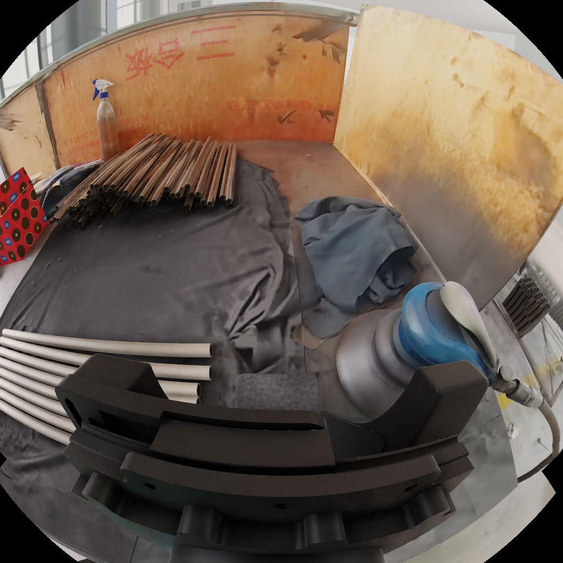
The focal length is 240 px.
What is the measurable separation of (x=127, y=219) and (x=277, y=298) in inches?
12.52

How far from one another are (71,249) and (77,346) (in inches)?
9.17

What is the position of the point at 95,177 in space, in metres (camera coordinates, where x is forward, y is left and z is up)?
(0.436, 0.472, 0.263)

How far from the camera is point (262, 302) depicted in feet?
0.829

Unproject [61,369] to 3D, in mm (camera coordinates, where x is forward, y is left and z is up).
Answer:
(161, 229, -92)

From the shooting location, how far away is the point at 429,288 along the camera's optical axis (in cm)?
16.0

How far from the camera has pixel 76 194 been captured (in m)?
0.378

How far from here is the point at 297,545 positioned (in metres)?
0.022

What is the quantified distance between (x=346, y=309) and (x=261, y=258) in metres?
0.122

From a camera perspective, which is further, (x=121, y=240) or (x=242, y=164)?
(x=242, y=164)

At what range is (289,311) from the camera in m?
0.246

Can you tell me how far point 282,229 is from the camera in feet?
1.119

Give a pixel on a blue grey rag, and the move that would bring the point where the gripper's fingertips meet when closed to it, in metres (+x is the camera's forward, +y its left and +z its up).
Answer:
(345, 241), offset (0.131, -0.078, 0.137)

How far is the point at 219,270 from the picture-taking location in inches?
11.08

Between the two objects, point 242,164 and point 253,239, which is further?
point 242,164

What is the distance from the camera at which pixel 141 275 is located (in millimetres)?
271

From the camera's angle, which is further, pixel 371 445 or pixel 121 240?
pixel 121 240

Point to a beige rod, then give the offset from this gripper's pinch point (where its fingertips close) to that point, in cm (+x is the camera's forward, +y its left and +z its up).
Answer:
(111, 347), offset (4.8, 16.5, 2.4)

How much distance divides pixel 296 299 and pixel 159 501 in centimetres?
23.5
